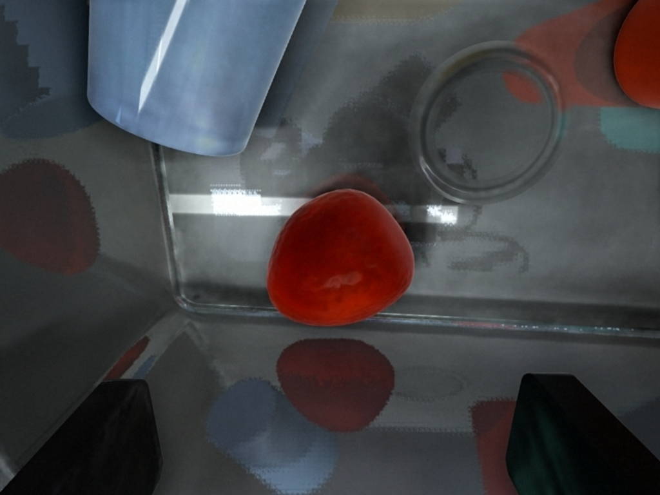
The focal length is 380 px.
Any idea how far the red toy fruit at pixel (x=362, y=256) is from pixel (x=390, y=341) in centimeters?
5 cm
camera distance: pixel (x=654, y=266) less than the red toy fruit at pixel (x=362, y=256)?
no
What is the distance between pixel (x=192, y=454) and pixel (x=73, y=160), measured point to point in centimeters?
8 cm
